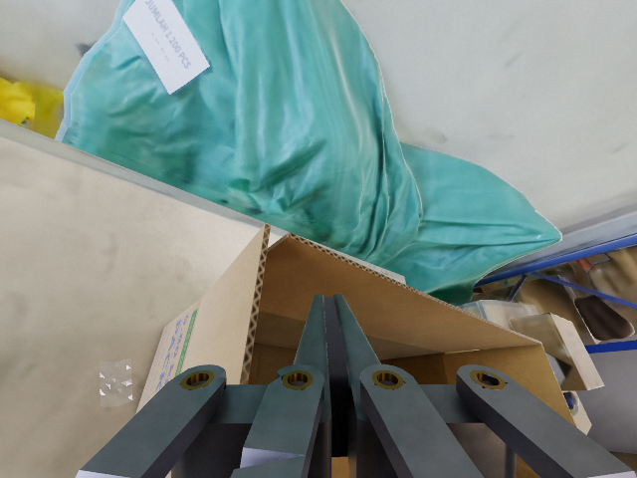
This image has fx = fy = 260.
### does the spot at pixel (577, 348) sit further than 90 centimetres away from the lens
Yep

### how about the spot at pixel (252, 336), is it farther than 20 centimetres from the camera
Nope

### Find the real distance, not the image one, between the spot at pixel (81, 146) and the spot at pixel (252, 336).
Roughly 62.9 centimetres

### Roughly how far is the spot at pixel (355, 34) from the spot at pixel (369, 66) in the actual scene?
Roughly 7.9 centimetres

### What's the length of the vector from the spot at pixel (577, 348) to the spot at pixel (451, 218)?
Roughly 98.5 centimetres

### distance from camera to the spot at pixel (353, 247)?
Roughly 89.1 centimetres

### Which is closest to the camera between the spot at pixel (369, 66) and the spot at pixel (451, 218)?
The spot at pixel (369, 66)

